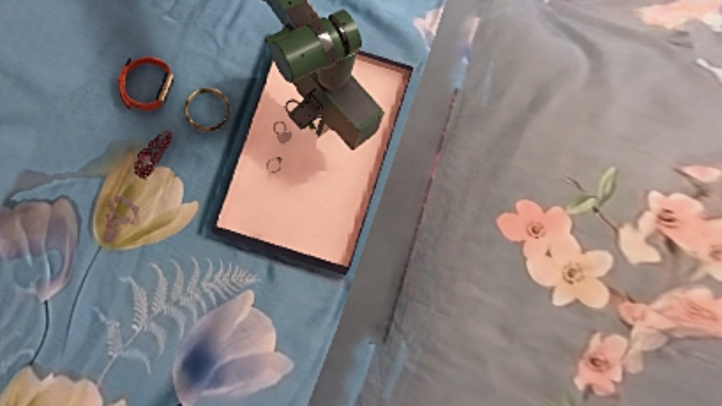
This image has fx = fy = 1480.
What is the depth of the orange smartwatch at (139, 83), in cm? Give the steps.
Real span ≈ 7.4 cm
Endpoints: (118, 83), (172, 83)
Apparent span = 172 − 118 = 54 px
Depth = focal length × real span ÷ apparent span = 1480 × 7.4 ÷ 54 = 202.8 cm
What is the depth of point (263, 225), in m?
1.96
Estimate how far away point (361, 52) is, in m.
2.04
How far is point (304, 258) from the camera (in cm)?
192.6
